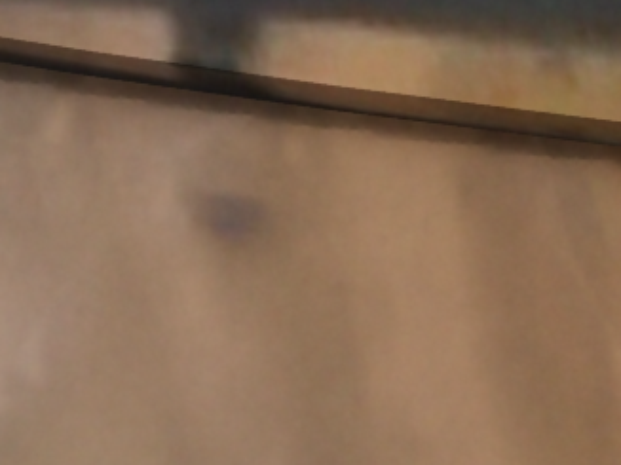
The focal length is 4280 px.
Query: depth of pixel (116, 395)
(a) 0.471 meters (b) 0.679 meters (c) 0.327 meters (d) 0.978 meters
Result: a
Query: Less than 0.63 meters from the camera: is that where pixel (84, 422) is?
(a) No (b) Yes
Result: b
Query: Give me the depth of pixel (545, 190).
(a) 0.272 meters (b) 0.483 meters (c) 0.087 meters (d) 0.154 meters
Result: b
Query: what depth is pixel (574, 240) at
(a) 0.481 meters (b) 0.317 meters
Result: a
